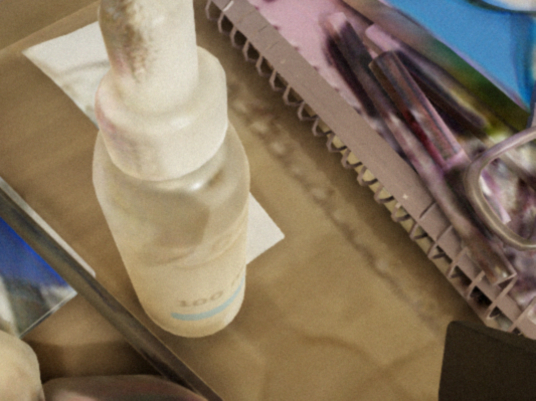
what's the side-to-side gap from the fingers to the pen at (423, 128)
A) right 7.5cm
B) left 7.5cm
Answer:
A)
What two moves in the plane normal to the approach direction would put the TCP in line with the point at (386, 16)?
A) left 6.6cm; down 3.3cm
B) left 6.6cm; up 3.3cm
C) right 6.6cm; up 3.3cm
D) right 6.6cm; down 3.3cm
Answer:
C)
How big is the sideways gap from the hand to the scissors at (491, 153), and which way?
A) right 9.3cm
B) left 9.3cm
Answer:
A)
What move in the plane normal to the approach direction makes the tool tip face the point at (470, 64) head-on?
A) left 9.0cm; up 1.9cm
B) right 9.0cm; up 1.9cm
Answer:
B)
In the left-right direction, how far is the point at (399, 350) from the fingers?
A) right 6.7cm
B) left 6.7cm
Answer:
A)
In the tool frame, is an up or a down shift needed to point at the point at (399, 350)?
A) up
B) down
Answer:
B)
